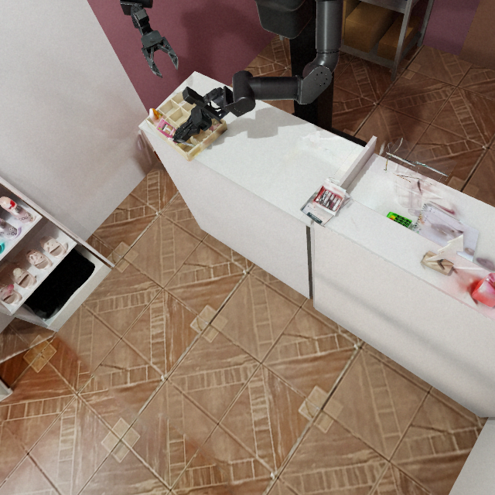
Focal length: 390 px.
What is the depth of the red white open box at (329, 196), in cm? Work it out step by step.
Physical span ≈ 8.9 cm
Endpoints: (323, 209), (336, 184)
Apparent span = √((336 - 323)² + (209 - 184)²) = 28 px
Depth = focal length × physical span / apparent span = 390 × 8.9 / 28 = 124.0 cm
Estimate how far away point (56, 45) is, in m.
1.867
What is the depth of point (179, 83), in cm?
263.9
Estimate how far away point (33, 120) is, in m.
1.964
